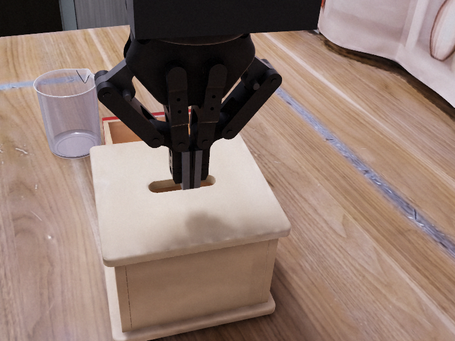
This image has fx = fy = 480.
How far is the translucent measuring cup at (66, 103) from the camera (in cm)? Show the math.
Actual span ≈ 11.6 cm
Endpoints: (62, 69), (74, 158)
Span in pixels = √((74 - 62)² + (158 - 69)²) = 90 px
Distance = focal length · actual span / span in pixels = 480 · 11.6 / 90 = 61.9 cm
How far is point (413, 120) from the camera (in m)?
0.761
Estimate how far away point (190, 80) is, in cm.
31.2
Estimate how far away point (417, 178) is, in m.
0.639
